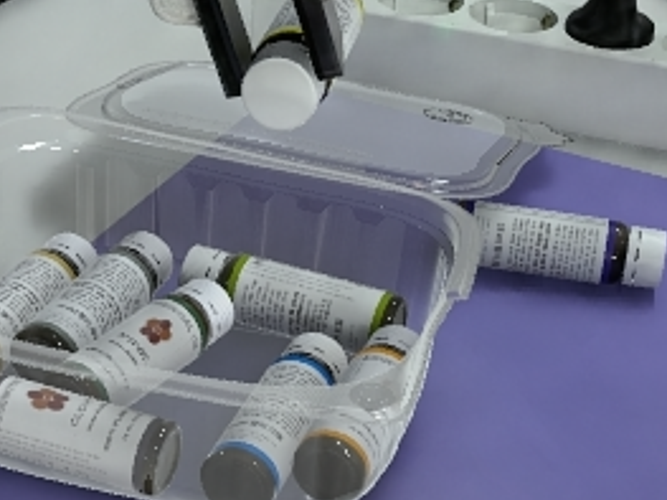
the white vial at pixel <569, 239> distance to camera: 29.0 inches
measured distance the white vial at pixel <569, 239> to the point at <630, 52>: 5.5 inches
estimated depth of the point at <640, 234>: 29.1 inches
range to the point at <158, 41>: 36.2 inches
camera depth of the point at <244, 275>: 27.1 inches
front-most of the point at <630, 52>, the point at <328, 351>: the point at <328, 351>
